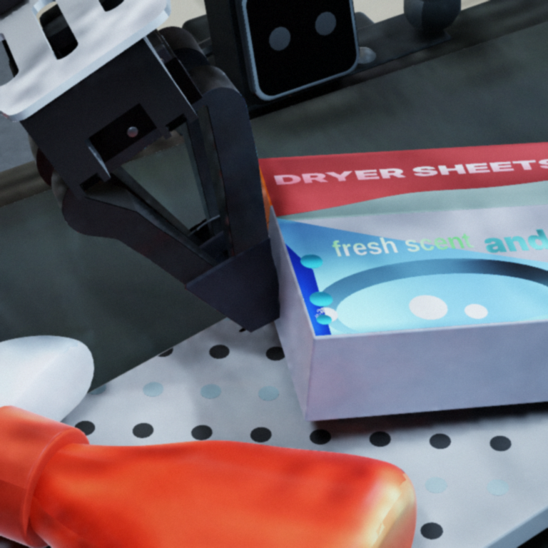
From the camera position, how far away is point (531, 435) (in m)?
0.55

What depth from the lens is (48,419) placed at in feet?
1.71

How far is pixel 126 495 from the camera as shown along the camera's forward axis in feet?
1.63

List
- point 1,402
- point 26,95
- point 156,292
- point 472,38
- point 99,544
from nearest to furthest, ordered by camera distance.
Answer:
1. point 26,95
2. point 99,544
3. point 1,402
4. point 156,292
5. point 472,38

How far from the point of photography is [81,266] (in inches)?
25.88

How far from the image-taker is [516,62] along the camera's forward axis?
0.73 meters

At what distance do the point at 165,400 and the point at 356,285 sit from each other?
6.8 cm

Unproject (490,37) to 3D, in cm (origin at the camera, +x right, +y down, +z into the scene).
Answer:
(7.9, -8.6, 74.9)

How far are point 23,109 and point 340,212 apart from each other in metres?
0.14

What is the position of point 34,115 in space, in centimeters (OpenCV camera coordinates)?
(-5.2, -3.4, 44.7)

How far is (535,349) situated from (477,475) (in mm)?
37

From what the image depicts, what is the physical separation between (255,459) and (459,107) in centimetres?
24.7

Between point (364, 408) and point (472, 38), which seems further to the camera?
point (472, 38)

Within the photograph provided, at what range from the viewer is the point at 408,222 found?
55.9 cm

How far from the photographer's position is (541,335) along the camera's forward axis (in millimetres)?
533

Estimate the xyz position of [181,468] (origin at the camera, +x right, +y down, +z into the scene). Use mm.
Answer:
(-22, 47, 498)

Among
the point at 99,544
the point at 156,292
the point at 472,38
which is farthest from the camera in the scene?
the point at 472,38

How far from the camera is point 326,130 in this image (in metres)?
0.71

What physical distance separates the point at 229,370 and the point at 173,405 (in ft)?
0.07

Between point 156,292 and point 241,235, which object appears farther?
point 156,292

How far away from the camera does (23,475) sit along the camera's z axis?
1.659 feet

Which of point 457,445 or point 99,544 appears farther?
point 457,445

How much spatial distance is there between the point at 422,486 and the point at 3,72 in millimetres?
1583
